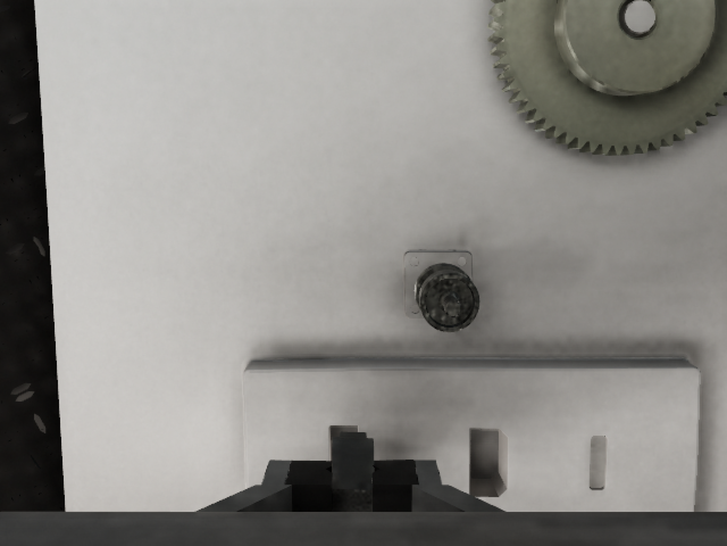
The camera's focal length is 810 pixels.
A string stretched from the small dark connector near <434, 286> to point <624, 206> would measure 0.059 metres.
A string stretched from point <64, 40> to point <207, 264> would measure 0.065 metres.
A string stretched from point <53, 26> to point <585, 482> would measure 0.176 metres.
A string stretched from point <177, 399> to point <187, 142> would measure 0.067 metres.
The small dark connector near <434, 286> is at a depth of 0.184 metres.
The distance between the lens and point <624, 206> is 0.207 metres.
Point <207, 264> is at a depth of 0.209 metres.
Along the camera's viewing axis, point <177, 399> is 0.214 metres out.
